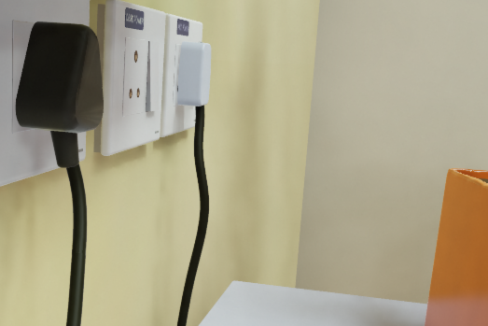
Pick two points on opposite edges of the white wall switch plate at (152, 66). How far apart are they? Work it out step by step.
Actual size ~ 4.5 cm
Opposite edges: (152, 41), (152, 111)
Size in the image = 111 - 41 = 70 px
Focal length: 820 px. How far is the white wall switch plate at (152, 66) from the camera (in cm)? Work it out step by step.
Depth = focal length * actual size / size in the image = 820 * 4.5 / 70 = 52.7 cm
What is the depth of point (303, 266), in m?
2.264
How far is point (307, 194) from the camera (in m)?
2.217
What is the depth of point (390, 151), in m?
2.154
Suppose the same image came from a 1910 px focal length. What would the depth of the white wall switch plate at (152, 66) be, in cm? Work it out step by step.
Depth = focal length * actual size / size in the image = 1910 * 4.5 / 70 = 122.8 cm
